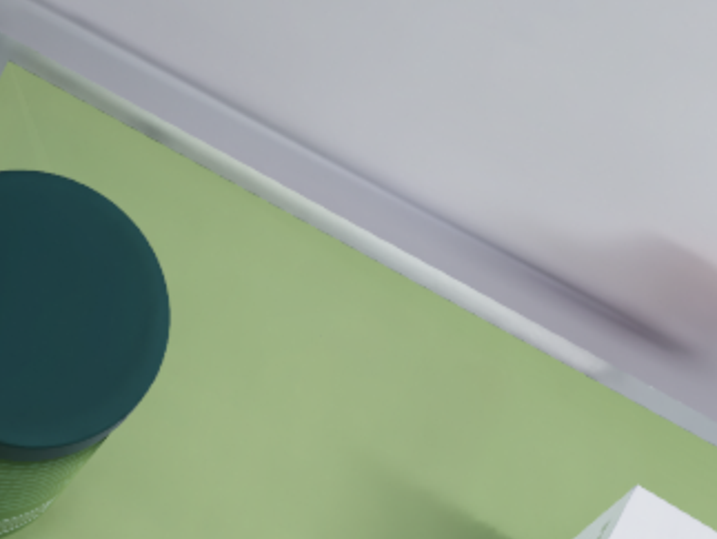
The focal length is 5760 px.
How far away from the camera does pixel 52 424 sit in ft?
6.74

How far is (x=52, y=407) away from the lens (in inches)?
81.00

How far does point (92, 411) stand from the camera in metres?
2.06

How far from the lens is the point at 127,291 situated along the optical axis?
6.815 feet

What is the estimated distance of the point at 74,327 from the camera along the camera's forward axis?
6.786ft

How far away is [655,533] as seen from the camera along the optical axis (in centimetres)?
212.2

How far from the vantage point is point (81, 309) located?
2.07 meters
